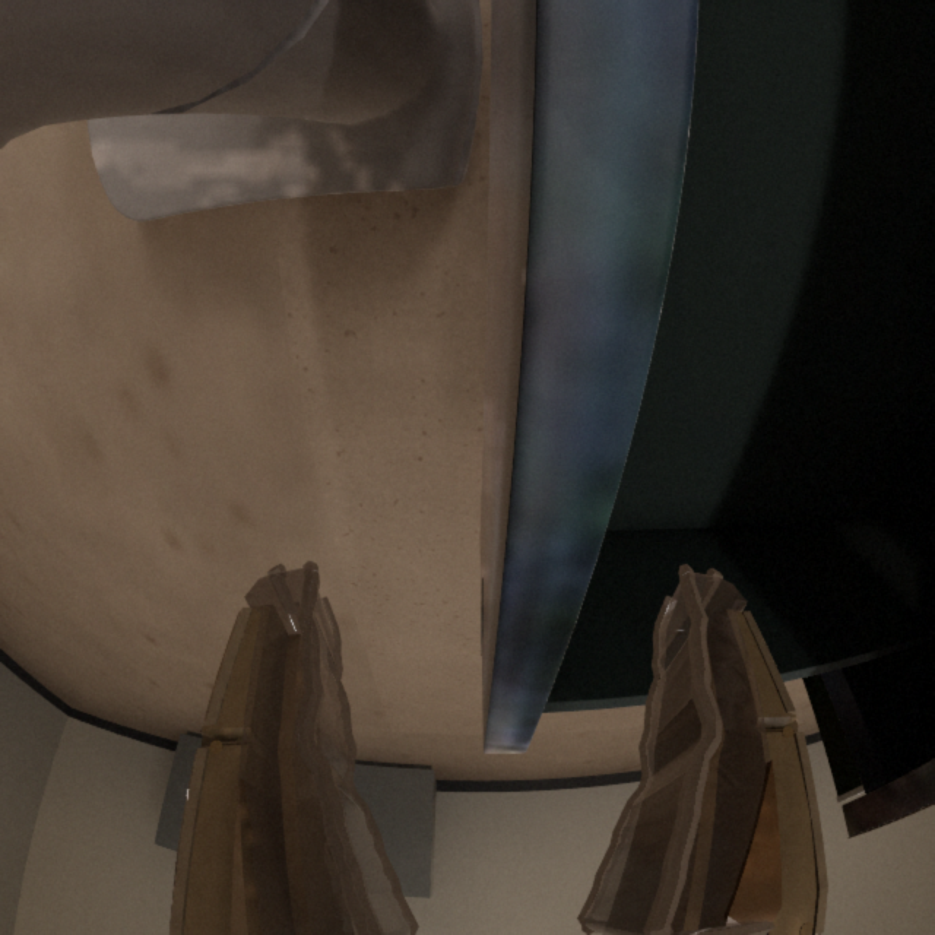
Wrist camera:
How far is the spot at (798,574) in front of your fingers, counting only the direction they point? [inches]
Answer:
~2.5 inches
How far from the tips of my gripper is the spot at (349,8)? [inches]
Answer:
~8.8 inches
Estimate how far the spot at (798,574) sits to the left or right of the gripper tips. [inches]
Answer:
7.1 inches right
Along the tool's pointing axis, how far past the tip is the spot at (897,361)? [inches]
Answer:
~4.1 inches
